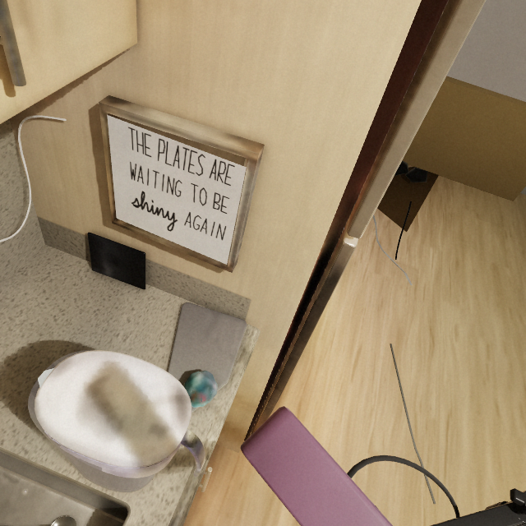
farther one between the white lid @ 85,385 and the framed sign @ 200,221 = the framed sign
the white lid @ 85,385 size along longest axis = 224 mm
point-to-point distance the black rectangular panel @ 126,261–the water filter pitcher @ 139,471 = 536 mm
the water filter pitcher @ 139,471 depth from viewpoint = 558 mm
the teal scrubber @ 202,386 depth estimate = 833 mm
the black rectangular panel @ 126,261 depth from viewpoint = 982 mm
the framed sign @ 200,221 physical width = 288 mm
